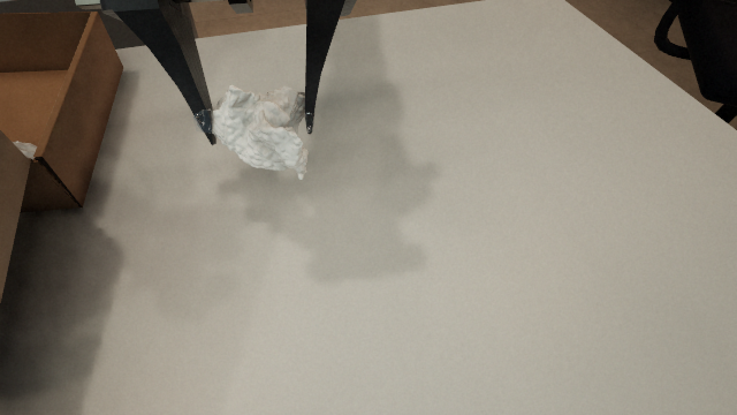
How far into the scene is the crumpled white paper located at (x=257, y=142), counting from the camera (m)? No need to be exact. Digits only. 0.24
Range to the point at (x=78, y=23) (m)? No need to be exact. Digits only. 0.38
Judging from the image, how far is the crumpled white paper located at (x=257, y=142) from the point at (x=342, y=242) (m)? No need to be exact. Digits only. 0.11
